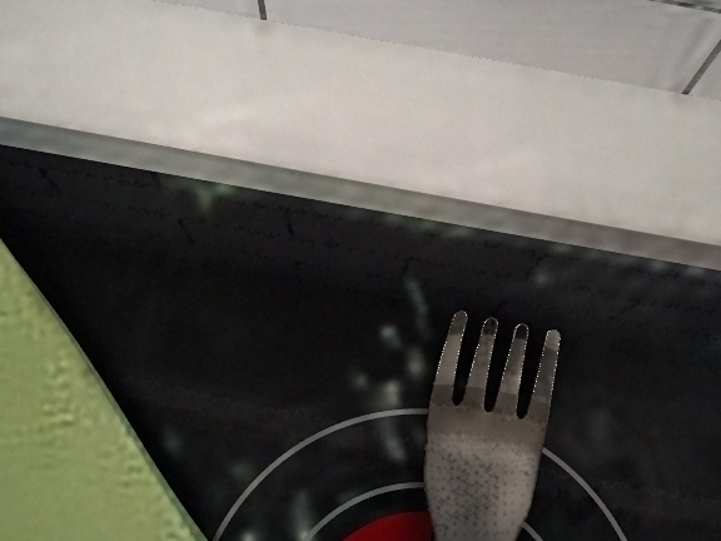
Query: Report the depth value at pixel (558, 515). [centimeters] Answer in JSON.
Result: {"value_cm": 18.6}
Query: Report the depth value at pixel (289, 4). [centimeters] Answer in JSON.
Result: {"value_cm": 20.8}
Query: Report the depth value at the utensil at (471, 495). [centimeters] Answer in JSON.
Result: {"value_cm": 18.2}
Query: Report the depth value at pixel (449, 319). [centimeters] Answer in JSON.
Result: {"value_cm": 19.5}
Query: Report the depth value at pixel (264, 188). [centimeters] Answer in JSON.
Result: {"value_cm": 20.1}
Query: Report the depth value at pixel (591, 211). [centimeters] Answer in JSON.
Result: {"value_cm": 20.7}
